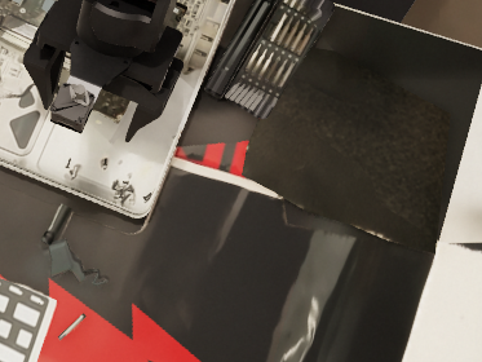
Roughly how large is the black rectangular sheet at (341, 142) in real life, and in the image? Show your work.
True span ~ 16.4 cm
Edges: (274, 106), (441, 196)
Span in pixels = sqrt((441 - 274)**2 + (196 - 106)**2) = 190 px
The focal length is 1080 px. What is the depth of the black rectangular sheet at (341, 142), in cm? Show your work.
Depth = focal length * true span / span in pixels = 1080 * 16.4 / 190 = 93.2 cm
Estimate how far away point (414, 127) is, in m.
0.938
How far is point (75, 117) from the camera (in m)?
0.765
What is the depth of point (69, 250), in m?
0.913
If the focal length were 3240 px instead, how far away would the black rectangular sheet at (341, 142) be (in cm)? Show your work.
Depth = focal length * true span / span in pixels = 3240 * 16.4 / 190 = 279.7 cm
